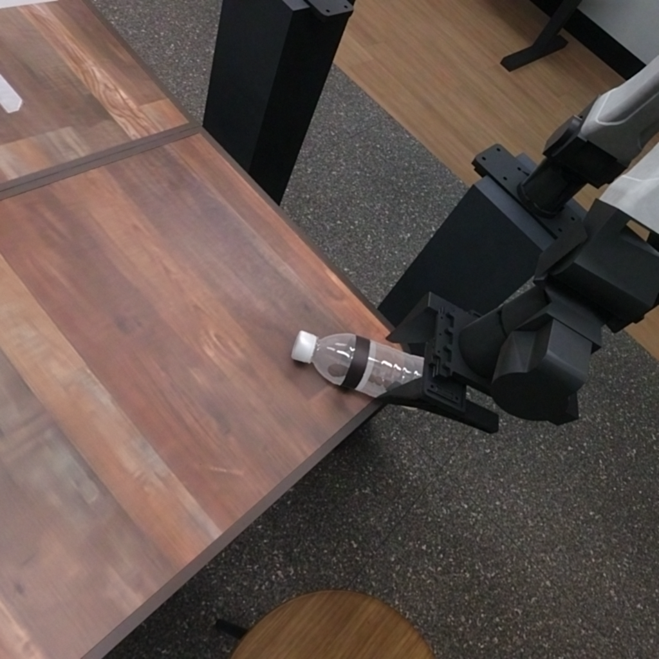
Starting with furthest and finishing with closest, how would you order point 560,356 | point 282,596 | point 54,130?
point 282,596
point 54,130
point 560,356

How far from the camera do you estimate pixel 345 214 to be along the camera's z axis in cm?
175.9

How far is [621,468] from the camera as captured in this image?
5.307 feet

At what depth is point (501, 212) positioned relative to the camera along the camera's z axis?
68.3 centimetres

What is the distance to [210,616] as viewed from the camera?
3.510 ft

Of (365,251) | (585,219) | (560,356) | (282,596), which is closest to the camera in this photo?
(560,356)

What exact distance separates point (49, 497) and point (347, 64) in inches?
85.24

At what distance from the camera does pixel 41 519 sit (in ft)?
1.49

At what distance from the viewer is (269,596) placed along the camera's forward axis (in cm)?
112.3

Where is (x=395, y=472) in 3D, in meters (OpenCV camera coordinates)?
(0.170, 0.369, 1.360)

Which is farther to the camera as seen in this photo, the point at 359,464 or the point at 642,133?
the point at 359,464

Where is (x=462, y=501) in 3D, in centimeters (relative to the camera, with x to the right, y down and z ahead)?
(34.8, 44.9, 138.4)

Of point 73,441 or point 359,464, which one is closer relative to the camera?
point 73,441

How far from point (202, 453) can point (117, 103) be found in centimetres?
49.7

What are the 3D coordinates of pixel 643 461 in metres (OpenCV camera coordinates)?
(0.988, 0.414, 1.661)

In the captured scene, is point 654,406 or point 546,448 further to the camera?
point 654,406

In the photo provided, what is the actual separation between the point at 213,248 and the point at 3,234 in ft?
0.74

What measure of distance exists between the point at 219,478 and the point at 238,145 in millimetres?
681

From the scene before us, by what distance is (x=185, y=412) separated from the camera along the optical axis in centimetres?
54.1

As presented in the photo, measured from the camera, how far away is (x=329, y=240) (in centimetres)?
167.8

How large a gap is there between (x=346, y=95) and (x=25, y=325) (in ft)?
6.05

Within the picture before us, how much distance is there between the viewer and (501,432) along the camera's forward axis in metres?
1.53

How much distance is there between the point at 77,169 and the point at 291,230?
10.67 inches
